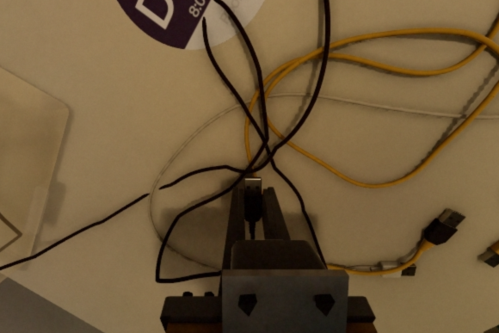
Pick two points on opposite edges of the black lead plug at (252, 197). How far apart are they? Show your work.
True size: about 4.2 cm
Edge pixels: (252, 177), (252, 234)
Size in pixels = 234 - 177 = 57 px
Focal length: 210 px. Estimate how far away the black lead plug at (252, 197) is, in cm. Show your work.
Depth = focal length * true size / size in pixels = 210 * 4.2 / 57 = 15.5 cm
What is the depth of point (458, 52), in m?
0.14
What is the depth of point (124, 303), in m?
0.26
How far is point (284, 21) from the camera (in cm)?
14.5
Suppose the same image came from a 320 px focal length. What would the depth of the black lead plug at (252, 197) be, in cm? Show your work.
Depth = focal length * true size / size in pixels = 320 * 4.2 / 57 = 23.6 cm
